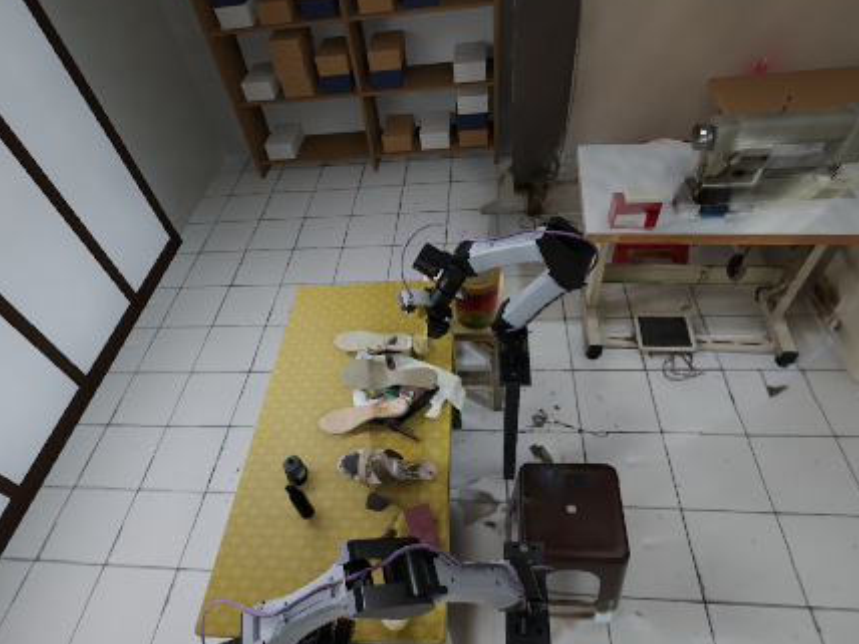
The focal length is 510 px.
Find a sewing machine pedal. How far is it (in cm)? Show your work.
Pixel: (677, 330)
Edge pixels: (636, 333), (693, 333)
Apparent span = 693 - 636 = 57 px
Actual span ≈ 23.3 cm
Distance = focal length · actual span / apparent span = 510 · 23.3 / 57 = 208.5 cm
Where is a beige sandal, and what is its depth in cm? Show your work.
Pixel: (380, 466)
Edge pixels: (339, 469), (437, 469)
Apparent span = 437 - 339 = 98 px
Actual span ≈ 23.0 cm
Distance = focal length · actual span / apparent span = 510 · 23.0 / 98 = 119.7 cm
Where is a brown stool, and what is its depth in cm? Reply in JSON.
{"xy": [536, 500], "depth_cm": 139.7}
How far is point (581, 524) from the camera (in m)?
1.343
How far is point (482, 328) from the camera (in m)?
1.716
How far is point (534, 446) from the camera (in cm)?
198.7
